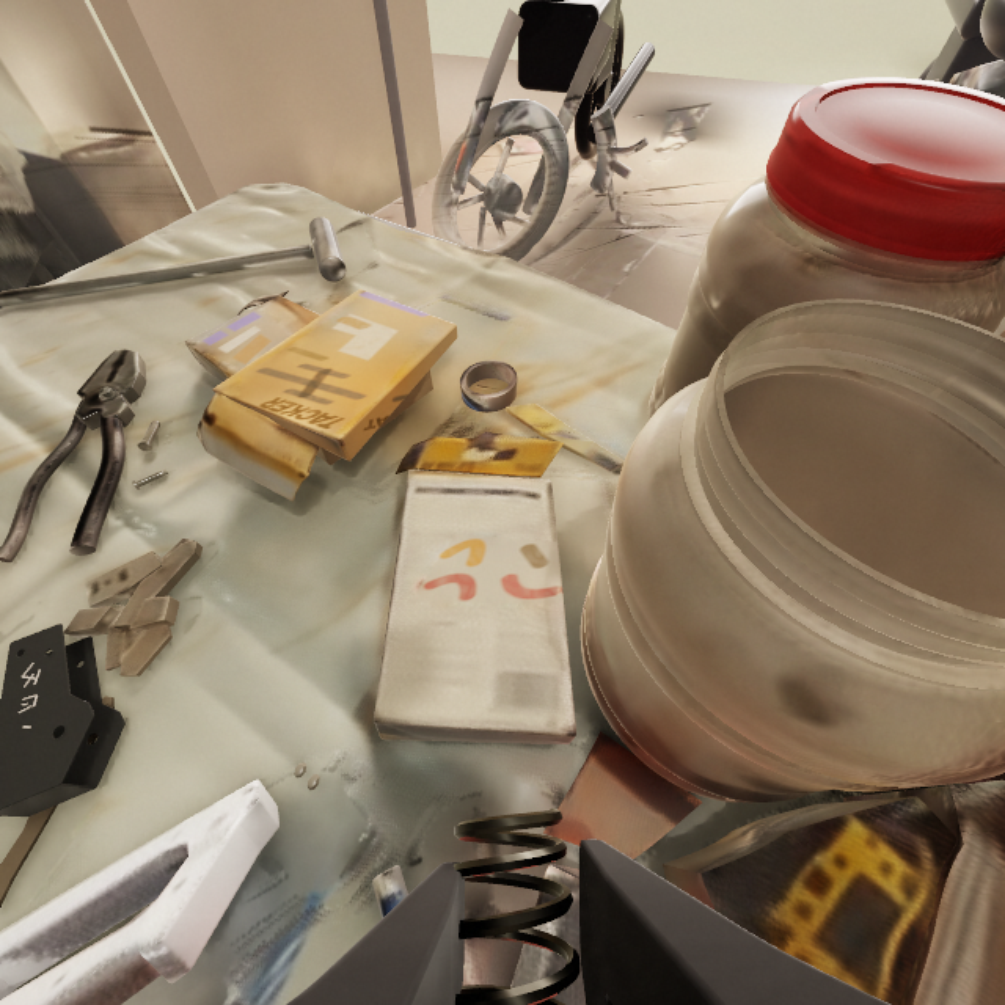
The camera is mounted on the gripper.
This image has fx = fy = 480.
To grasp the white box located at (492,628), the gripper must open about 10.3cm.
Judging by eye, the wheeled vehicle located at (453,173) is 161.8cm from the camera.
A straight line from the wheeled vehicle located at (453,173) to the small spring located at (489,829) would be 194.2cm long.
Lengthwise, the white box located at (492,628) comes in at around 20.6cm.
Physically, the yellow box located at (385,339) is about 20.9cm in length.
The camera sees the white stapler located at (212,873) at a depth of 20.9cm.
